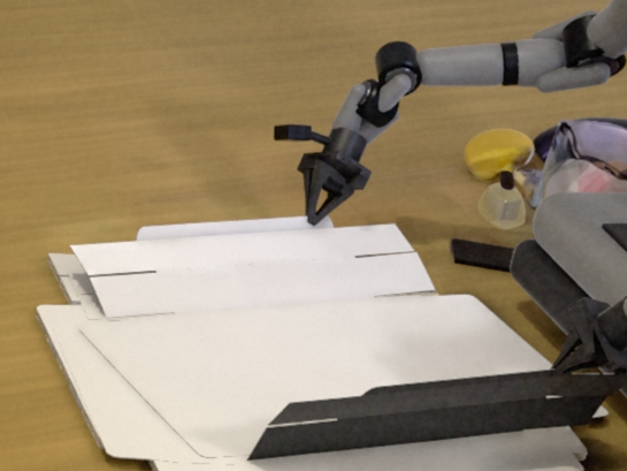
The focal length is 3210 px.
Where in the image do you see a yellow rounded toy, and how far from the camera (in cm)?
[481,157], 505.8 cm

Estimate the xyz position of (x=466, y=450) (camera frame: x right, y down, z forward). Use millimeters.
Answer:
(200, 282, 4197)

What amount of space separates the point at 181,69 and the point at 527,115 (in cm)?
59.1

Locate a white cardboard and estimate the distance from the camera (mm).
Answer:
(281, 361), 4328 mm

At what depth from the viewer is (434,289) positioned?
15.162 ft

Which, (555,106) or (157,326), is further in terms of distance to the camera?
(555,106)

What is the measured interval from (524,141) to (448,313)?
0.61 meters

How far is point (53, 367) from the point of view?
420.5 centimetres

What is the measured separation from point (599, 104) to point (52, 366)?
156.4 cm

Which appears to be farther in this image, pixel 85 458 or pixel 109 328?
pixel 109 328

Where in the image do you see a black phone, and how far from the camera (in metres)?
(467, 251), 4.790 metres

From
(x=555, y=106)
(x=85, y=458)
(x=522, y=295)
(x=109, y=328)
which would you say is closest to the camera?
(x=85, y=458)

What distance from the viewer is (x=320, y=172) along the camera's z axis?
4.61 meters

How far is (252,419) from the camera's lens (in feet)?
13.64

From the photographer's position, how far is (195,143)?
4.97 m

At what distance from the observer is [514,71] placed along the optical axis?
4.63 m

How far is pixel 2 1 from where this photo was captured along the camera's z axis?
5.33 metres

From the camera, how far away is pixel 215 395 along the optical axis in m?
4.20

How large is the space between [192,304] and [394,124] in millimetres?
883

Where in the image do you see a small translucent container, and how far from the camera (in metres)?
(511, 210), 4.906 metres

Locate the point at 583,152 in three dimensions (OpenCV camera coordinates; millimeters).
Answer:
(408, -125, 4849)
